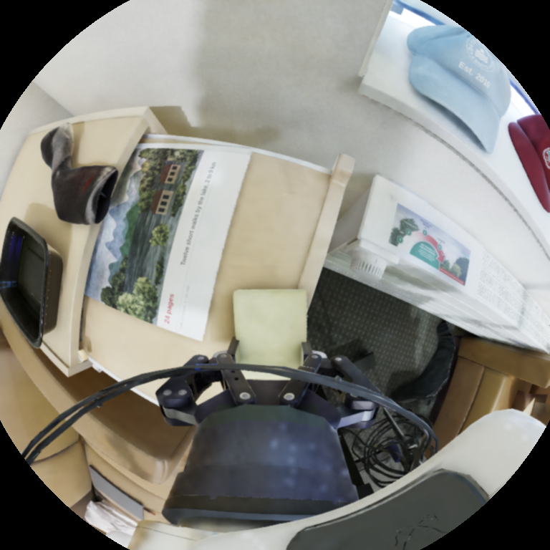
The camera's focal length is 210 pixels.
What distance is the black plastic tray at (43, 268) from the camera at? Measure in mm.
About 184 mm.
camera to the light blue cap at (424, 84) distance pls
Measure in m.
About 0.128 m.
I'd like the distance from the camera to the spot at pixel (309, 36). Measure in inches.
About 4.7 in.
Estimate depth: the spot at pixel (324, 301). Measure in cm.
About 91.8 cm.
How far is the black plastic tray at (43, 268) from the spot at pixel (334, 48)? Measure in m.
About 0.466 m.
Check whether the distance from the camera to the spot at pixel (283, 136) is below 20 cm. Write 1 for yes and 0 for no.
0
